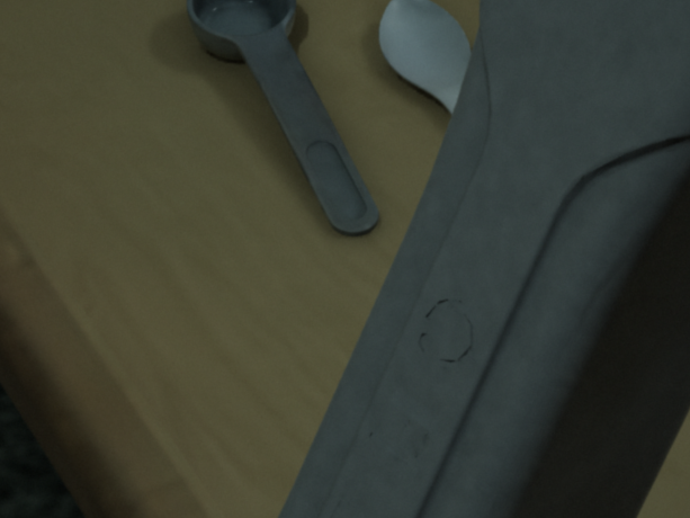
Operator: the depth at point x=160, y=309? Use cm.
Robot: 106.2 centimetres.
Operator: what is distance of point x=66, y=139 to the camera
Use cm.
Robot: 113.6 centimetres.
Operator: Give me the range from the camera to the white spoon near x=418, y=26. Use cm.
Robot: 117.7 centimetres.
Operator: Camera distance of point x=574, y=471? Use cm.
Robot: 55.2 centimetres.
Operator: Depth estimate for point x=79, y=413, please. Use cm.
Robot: 102.4 centimetres.
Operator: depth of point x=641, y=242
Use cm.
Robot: 52.6 centimetres.
